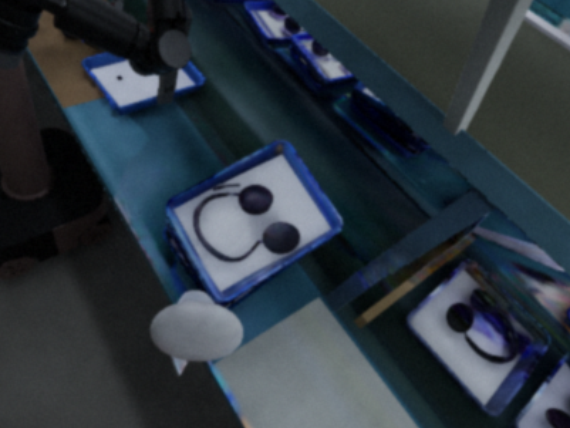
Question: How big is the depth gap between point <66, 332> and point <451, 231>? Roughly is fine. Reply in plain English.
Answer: Depth difference is 0.8 m.

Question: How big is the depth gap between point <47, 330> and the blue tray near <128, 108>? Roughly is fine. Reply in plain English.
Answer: Depth difference is 0.3 m.

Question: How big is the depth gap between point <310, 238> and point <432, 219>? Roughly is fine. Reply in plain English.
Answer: Depth difference is 0.2 m.

